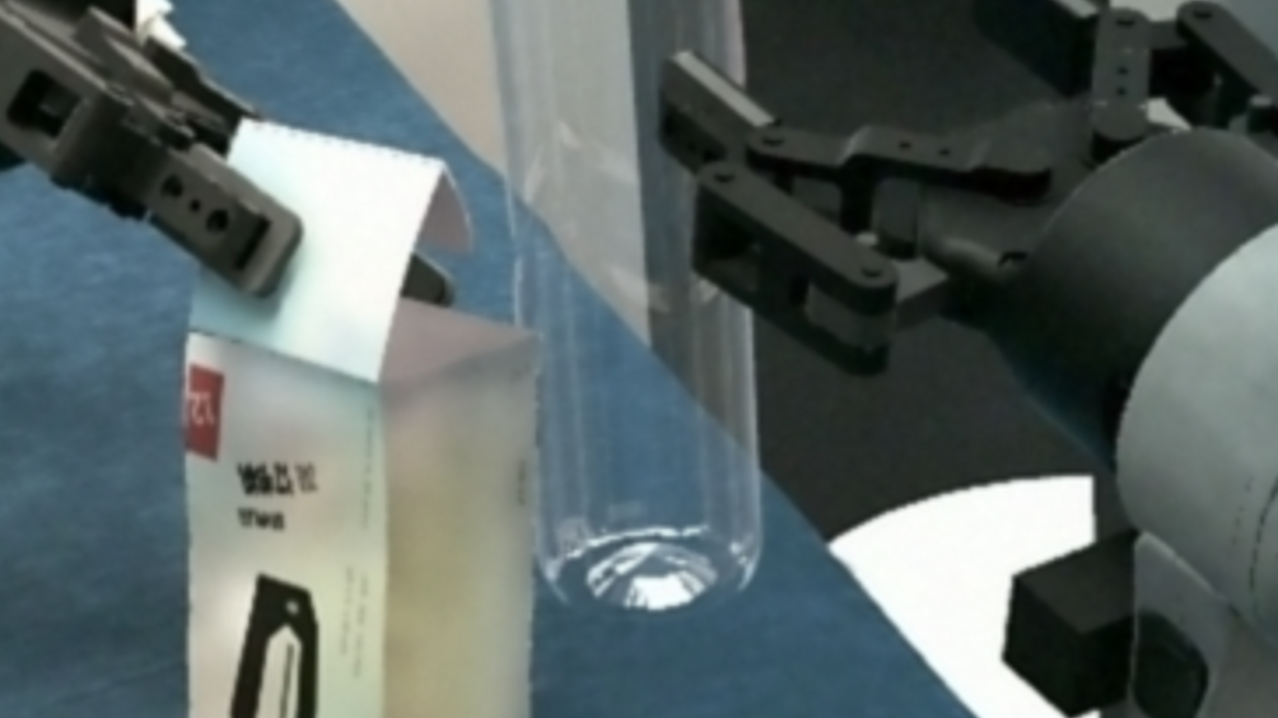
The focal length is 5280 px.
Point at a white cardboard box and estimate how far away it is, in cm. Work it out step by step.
Location: (390, 411)
Edges: (189, 498), (535, 509)
Size in the image = √((535 − 189)² + (509 − 498)²) = 346 px
Real size ≈ 8.4 cm
Distance = focal length × real size ÷ size in the image = 5280 × 8.4 ÷ 346 = 128.2 cm
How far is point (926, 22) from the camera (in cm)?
186.6
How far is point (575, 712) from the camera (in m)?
1.354
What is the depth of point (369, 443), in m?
1.233
